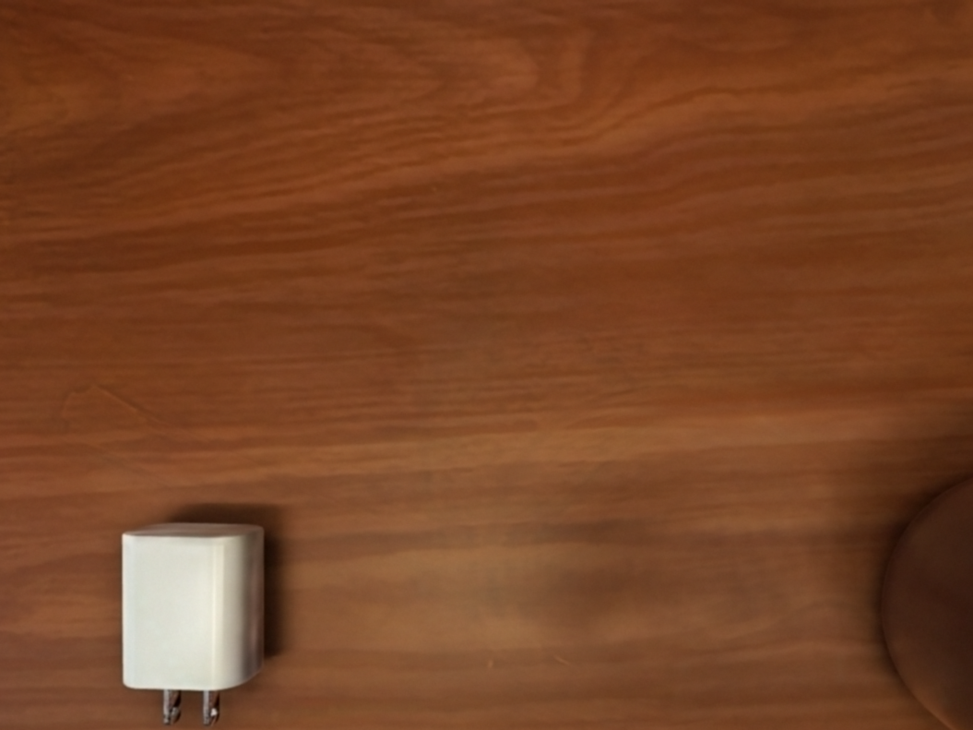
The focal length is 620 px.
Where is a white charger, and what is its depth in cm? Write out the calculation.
Location: (195, 640)
Opposite edges: (193, 523), (193, 689)
Apparent size = 689 - 523 = 166 px
True size ≈ 5.1 cm
Distance from the camera = focal length · true size / apparent size = 620 · 5.1 / 166 = 19.0 cm
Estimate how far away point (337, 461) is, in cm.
20.9
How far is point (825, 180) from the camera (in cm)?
20.4
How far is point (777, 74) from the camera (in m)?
0.203
